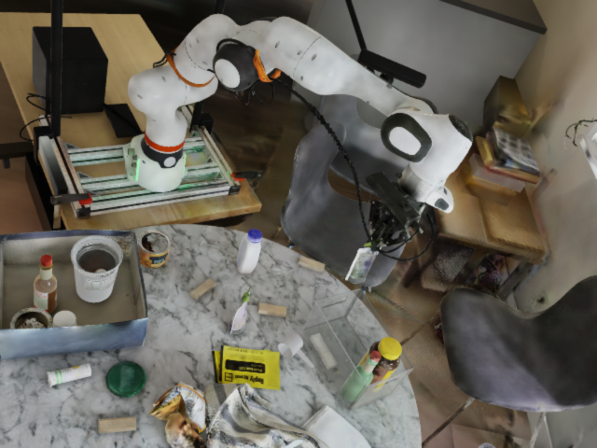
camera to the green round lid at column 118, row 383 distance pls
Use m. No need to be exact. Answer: 1.3
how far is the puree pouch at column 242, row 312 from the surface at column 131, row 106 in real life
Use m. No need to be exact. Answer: 1.0
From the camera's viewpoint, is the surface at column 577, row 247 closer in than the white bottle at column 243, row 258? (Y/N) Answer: N
